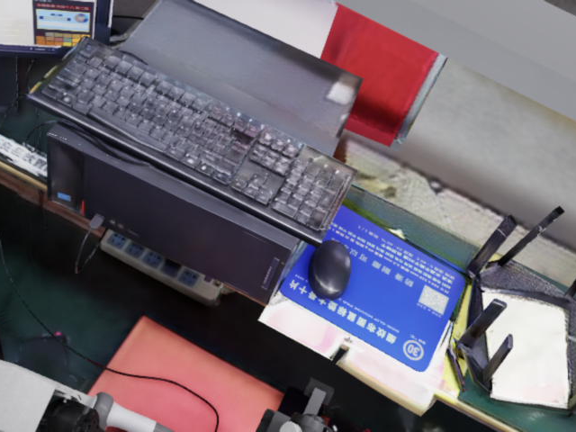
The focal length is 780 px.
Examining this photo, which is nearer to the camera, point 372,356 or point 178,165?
point 178,165

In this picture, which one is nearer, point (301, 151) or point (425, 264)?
point (301, 151)

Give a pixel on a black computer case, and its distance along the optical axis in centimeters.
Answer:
[230, 247], 110.6 centimeters

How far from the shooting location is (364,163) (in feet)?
9.847

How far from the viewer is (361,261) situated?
1264 mm

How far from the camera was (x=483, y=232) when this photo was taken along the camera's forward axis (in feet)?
9.638

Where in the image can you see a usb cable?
(94, 220)

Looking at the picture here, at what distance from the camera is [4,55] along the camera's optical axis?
124.4 centimetres

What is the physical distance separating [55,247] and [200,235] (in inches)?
24.78

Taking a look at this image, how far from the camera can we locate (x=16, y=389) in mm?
1088

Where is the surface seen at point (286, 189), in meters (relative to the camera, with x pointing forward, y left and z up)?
(1.081, 0.002, 0.037)

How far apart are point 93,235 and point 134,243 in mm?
98

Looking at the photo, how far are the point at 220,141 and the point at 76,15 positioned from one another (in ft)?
1.032

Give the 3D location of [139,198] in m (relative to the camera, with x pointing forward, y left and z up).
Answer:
(1.100, 0.210, 0.025)

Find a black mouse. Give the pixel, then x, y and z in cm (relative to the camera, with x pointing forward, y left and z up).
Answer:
(330, 269), at (120.4, -6.6, -8.3)

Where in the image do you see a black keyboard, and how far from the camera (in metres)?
[127,112], 1.097 metres

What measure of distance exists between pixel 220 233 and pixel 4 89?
489 mm

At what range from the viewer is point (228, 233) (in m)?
1.083

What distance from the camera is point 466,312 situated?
126.4 centimetres

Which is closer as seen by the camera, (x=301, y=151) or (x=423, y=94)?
(x=301, y=151)

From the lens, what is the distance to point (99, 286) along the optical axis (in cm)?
159.6
